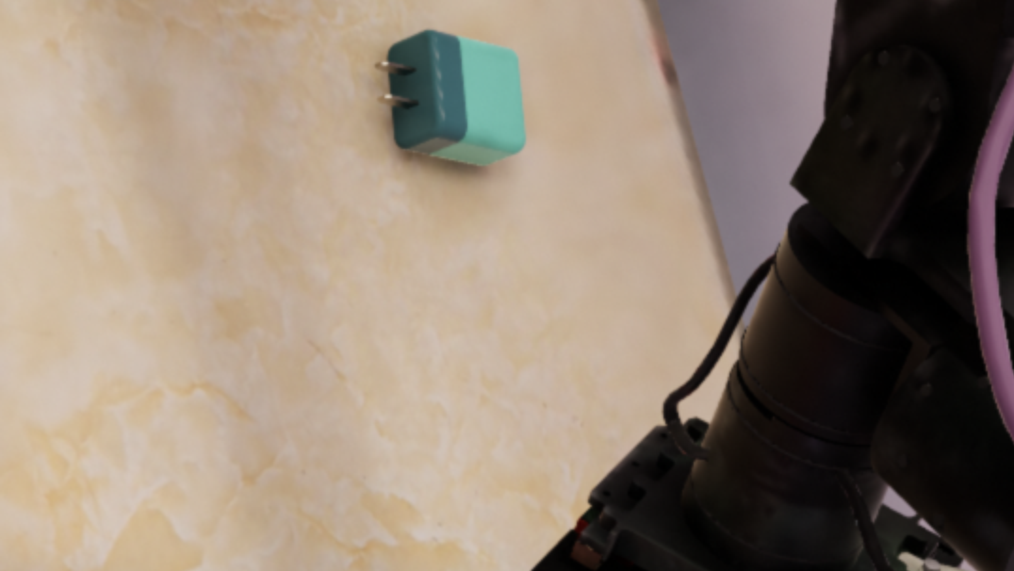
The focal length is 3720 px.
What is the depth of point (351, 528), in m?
1.321
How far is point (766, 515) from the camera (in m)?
1.101
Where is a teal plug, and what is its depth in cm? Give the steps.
Position in the image: (479, 83)
Opposite edges: (388, 84), (523, 111)
Apparent size = √((523 − 388)² + (111 − 84)²) = 138 px
Real size ≈ 5.2 cm
Depth = focal length × real size / apparent size = 3720 × 5.2 / 138 = 140.2 cm
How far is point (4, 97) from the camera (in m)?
1.247
